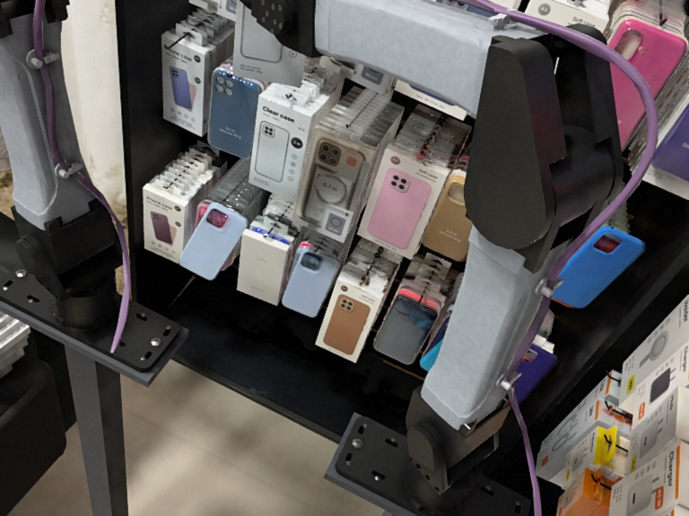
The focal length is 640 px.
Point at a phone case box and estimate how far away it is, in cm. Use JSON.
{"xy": [186, 81], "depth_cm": 110.4}
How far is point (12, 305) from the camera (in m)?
0.70
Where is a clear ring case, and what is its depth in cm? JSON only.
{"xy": [335, 181], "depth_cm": 101.7}
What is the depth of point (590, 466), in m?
0.91
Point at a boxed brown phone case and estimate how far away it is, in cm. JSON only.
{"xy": [356, 307], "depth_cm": 118.8}
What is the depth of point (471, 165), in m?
0.41
